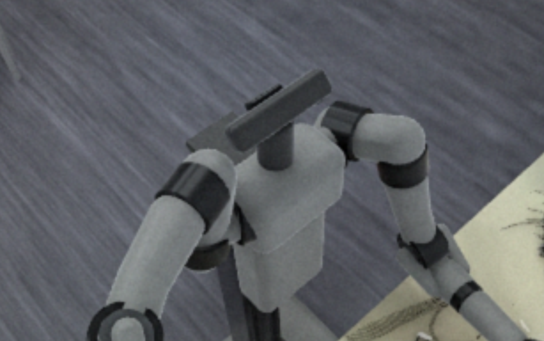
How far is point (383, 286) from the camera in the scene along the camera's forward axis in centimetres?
232.2

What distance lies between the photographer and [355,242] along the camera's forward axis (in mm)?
2440

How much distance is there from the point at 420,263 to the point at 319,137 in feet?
1.112

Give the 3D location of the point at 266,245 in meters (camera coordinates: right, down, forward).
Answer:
(-0.008, 0.121, 1.040)

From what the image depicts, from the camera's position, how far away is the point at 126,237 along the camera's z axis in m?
2.497

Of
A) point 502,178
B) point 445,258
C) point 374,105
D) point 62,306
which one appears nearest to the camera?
point 445,258

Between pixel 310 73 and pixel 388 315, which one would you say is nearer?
pixel 310 73

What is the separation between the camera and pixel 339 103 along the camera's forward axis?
1112 millimetres

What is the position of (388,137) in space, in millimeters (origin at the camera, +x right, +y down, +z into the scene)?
(187, -52, 1035)

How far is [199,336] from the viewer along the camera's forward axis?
2.238 m

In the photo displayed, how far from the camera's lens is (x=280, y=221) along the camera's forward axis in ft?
3.313

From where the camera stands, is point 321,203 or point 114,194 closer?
point 321,203

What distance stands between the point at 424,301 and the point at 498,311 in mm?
364

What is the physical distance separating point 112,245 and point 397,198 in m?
1.601

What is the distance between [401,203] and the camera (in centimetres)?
112.8

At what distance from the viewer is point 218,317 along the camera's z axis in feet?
7.477

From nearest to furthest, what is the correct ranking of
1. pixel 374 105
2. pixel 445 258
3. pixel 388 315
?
pixel 445 258, pixel 388 315, pixel 374 105

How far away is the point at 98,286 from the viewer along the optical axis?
237.2 cm

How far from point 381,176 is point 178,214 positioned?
0.401 m

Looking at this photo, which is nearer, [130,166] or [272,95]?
[272,95]

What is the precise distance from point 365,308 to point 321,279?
19.1cm

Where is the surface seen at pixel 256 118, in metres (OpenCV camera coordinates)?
(-0.022, -0.072, 0.897)

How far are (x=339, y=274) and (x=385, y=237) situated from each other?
24.0cm
